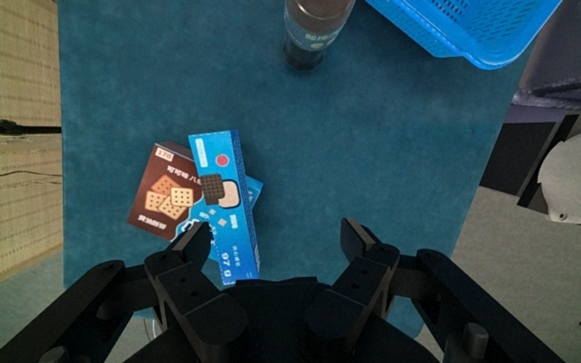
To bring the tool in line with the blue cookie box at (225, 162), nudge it left.
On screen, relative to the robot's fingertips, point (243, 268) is lower.
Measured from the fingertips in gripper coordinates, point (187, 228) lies 138 mm to the left, 83 mm down and 189 mm forward.
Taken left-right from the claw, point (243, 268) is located 47 mm to the left.
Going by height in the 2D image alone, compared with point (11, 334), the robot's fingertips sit higher.
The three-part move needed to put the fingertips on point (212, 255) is 104 mm to the left, 131 mm down and 188 mm forward.
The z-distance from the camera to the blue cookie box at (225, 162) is 282 mm.
